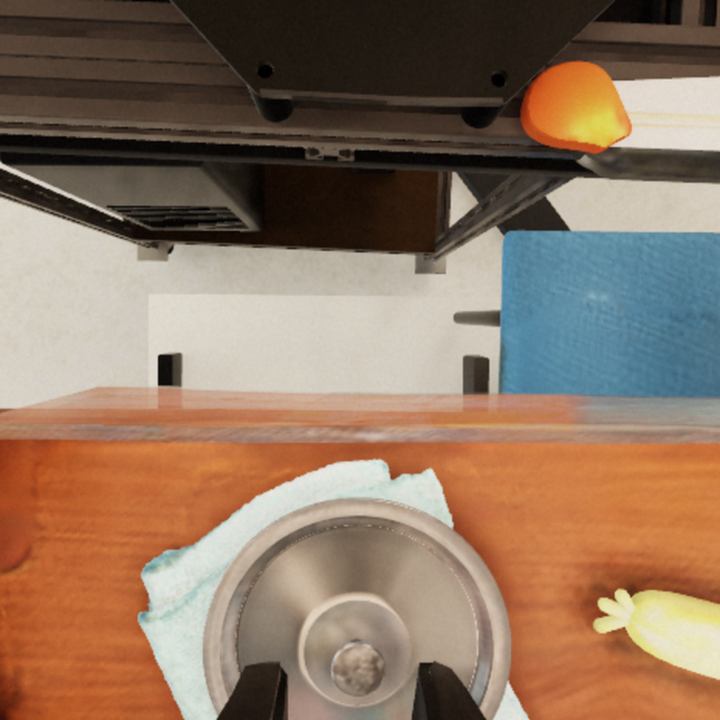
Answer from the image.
Input: Could you figure out which of point (510,89) and point (632,491) is farther away?
Output: point (632,491)
Input: Could you figure out which of point (268,95) and the yellow green handled utensil at (658,620) is farther away?
Output: yellow green handled utensil at (658,620)
Input: Tell me whether point (98,17) is closer to the camera than point (569,169). Yes or no?
Output: Yes
Input: Please estimate how far the light teal cloth at (171,573) lies from point (116,102). Use cm. Number only.
Output: 16.0
Input: In this picture, how far from the camera is the light teal cloth at (171,573) (cm)? Number only.
Output: 16.8
Input: Give me the depth of point (116,102). Use cm. Number only.
Output: 15.9
Input: How far does the camera sit from point (65,651) (cm)? Number only.
Output: 17.4
